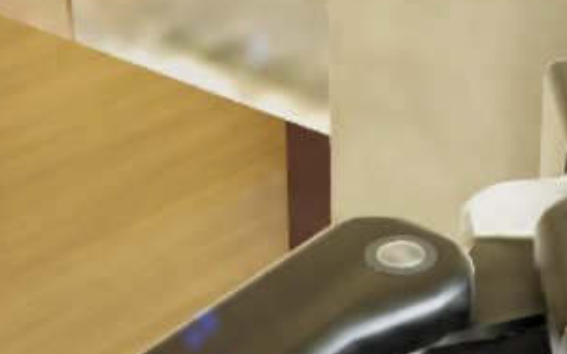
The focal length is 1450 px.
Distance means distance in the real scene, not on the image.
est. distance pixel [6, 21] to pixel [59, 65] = 6 centimetres
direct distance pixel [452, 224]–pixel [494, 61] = 3 centimetres
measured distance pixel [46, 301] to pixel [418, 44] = 97 centimetres
